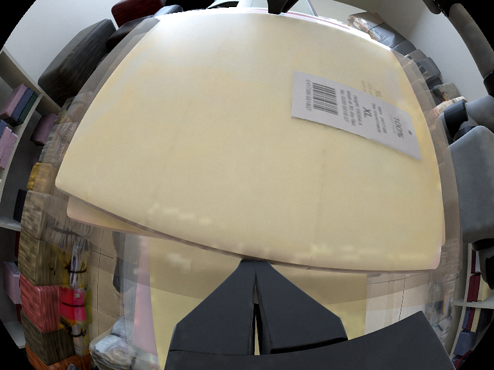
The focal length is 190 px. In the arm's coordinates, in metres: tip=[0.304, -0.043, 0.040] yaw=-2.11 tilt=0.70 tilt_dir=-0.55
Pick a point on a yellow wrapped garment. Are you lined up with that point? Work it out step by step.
Yellow wrapped garment: pixel (208, 124)
Going straight down, the gripper lands at: (251, 249)
Gap right in the image ≈ -0.023 m
Gap up in the image ≈ 0.068 m
Image right, in the arm's axes = (cos(yaw), sin(yaw)) = (cos(-2.11), sin(-2.11)) = (-0.513, -0.858)
Image up, in the arm's axes = (-sin(yaw), cos(yaw)) = (0.858, -0.513)
Move = gap right × image right + gap up × image up = -0.023 × (-0.513, -0.858) + 0.068 × (0.858, -0.513) = (0.070, -0.015) m
Goal = tip + move = (0.304, -0.043) + (0.070, -0.015) = (0.374, -0.058) m
Distance to move = √(0.070² + (-0.015)²) = 0.072 m
Lined up (within 0.02 m)? 0.072 ≥ 0.02, so no
